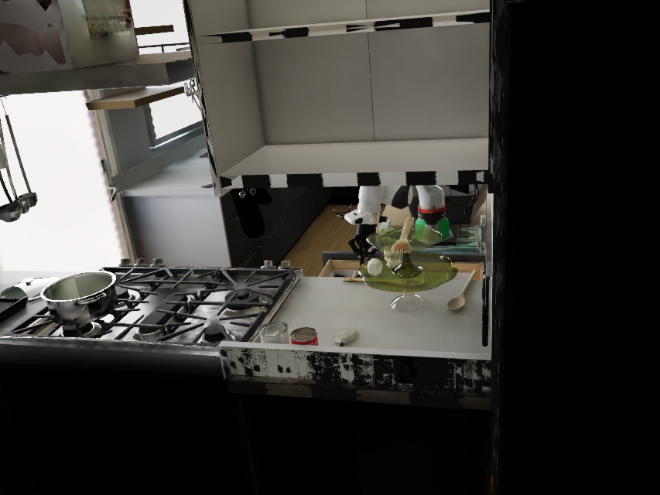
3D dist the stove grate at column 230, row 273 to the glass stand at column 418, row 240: 0.75m
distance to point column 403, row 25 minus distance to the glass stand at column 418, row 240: -0.62m
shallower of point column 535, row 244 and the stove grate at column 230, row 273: Point column 535, row 244
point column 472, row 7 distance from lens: 1.37m
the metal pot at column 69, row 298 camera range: 1.98m
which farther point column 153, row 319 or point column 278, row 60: Point column 153, row 319
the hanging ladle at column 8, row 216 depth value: 1.77m
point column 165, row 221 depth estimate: 3.57m
